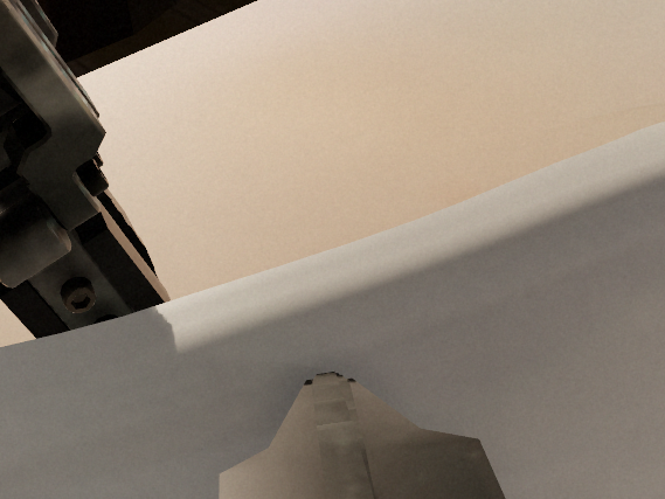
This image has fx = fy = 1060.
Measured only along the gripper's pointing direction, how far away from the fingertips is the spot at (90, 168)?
about 0.6 inches

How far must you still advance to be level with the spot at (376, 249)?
about 0.3 inches

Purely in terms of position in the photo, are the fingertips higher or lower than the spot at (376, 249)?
lower

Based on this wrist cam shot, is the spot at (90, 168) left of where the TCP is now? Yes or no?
yes

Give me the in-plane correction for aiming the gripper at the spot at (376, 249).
0.3 inches right, 0.6 inches up

